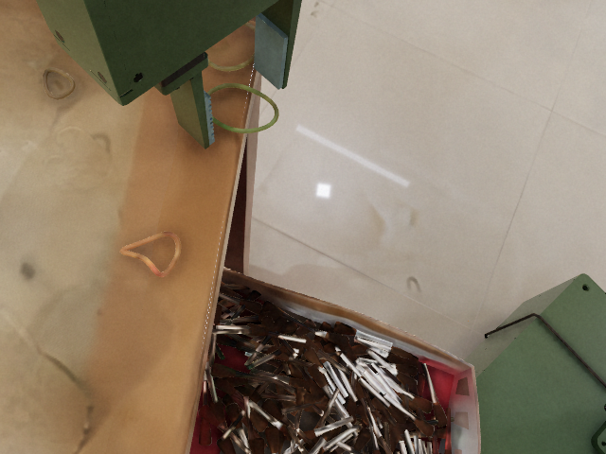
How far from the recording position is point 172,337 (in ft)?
0.887

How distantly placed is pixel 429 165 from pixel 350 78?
290mm

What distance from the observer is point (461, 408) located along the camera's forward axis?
479mm

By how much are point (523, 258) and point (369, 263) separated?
1.123ft

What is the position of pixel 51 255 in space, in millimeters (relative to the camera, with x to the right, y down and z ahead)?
(-135, 15, 279)

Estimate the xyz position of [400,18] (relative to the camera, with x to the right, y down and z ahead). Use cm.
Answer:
(25.2, -54.1, 135.3)

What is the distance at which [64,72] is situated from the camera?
0.319m

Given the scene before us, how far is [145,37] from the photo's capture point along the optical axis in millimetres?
185

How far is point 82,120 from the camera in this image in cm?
31.2

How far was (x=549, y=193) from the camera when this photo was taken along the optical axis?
1205mm

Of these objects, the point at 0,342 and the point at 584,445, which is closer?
the point at 0,342

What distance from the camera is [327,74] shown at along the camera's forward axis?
4.137ft

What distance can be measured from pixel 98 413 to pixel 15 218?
11.6cm

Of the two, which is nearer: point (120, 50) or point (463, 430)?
point (120, 50)

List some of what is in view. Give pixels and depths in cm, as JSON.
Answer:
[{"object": "green rubber band", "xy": [258, 93], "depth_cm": 32.9}, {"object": "small brown rubber band", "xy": [46, 72], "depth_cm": 31.8}, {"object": "pale orange rubber band", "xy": [171, 266], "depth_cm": 28.0}]

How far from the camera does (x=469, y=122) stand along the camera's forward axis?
1.254 metres

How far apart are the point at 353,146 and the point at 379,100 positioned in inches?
5.73

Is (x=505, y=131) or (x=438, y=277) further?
(x=505, y=131)
